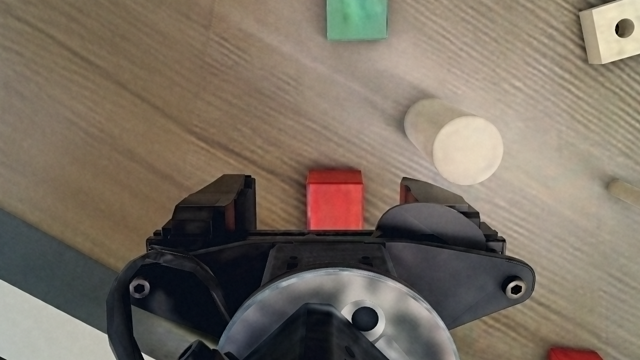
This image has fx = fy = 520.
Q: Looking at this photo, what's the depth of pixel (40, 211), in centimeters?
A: The camera is 31.9cm from pixel (40, 211).
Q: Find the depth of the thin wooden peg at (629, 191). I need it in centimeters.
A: Approximately 28.5cm.
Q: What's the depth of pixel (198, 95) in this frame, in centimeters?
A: Roughly 30.0cm from the viewpoint.
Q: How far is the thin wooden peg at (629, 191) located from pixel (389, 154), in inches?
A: Best guess: 5.2in.
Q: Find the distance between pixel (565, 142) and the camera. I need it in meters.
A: Maybe 0.300m.
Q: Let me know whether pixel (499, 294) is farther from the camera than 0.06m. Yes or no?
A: yes
